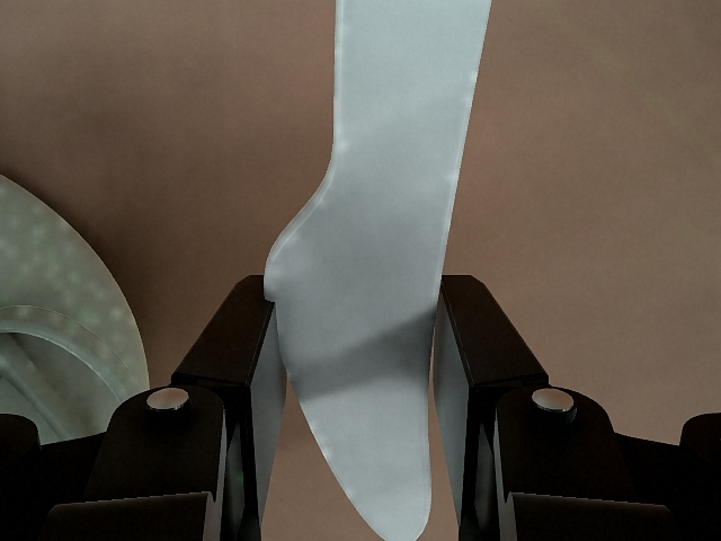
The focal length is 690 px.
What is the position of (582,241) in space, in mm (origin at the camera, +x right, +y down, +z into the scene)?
(114, -15, 354)

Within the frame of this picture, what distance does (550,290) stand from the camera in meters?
0.370

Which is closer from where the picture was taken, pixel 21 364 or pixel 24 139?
pixel 21 364

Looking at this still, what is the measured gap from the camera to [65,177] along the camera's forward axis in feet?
1.090

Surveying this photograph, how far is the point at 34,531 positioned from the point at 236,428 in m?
0.023

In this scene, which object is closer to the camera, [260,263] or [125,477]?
[125,477]

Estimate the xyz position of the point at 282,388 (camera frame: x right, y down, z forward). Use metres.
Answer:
(-0.013, 0.020, 0.117)

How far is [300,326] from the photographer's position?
110mm

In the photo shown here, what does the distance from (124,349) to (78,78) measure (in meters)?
0.122

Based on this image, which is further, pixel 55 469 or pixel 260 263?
pixel 260 263

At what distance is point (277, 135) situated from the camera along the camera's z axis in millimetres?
323

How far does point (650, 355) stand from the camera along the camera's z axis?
39.4 cm

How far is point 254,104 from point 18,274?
0.123 m

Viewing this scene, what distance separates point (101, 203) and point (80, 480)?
0.289 metres

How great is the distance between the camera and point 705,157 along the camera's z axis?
331 mm

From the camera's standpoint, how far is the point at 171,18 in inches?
11.61

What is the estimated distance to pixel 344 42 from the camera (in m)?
0.085
